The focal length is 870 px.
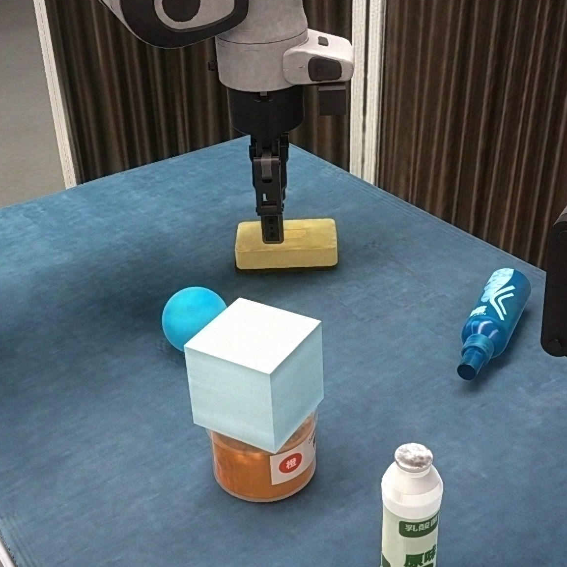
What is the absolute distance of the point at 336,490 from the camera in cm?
66.1

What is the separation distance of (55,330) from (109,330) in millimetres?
55

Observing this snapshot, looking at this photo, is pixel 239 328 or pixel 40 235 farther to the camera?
pixel 40 235

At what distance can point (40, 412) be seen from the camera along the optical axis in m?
0.76

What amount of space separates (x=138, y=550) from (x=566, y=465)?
0.33 m

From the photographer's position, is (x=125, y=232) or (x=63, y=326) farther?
(x=125, y=232)

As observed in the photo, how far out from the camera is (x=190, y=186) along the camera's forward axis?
1.15 metres

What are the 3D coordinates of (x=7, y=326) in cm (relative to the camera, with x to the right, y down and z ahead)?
(-27.7, 4.4, 87.7)

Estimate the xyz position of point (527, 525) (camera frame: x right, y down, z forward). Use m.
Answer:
(0.174, 0.172, 0.623)

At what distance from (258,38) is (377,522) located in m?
0.43

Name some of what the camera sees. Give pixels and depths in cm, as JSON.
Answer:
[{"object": "blue cube", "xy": [251, 385], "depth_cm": 58.2}, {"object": "blue spray bottle", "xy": [512, 292], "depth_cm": 81.4}, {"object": "yellow block", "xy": [319, 249], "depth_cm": 92.8}]

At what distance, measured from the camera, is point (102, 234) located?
1.04 m

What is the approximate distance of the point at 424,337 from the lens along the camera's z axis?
82.8 cm

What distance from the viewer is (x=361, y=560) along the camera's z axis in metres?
0.60

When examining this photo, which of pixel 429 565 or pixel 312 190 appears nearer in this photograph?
pixel 429 565

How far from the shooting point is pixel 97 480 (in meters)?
0.68

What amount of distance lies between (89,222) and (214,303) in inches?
13.22

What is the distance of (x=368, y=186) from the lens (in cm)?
111.8
